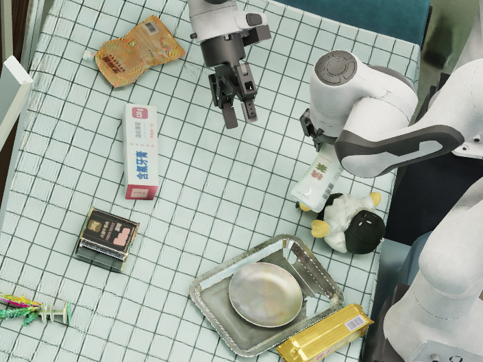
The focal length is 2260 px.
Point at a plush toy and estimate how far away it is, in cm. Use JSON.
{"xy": [353, 221], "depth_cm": 405.0}
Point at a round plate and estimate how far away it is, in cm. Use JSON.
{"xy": [275, 291], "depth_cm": 400.3}
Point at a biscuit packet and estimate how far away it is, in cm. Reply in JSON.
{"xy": [354, 327], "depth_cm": 394.3}
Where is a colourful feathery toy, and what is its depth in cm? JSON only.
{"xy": [18, 312], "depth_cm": 388.1}
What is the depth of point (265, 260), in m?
4.04
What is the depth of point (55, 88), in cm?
418.0
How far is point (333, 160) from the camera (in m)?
3.98
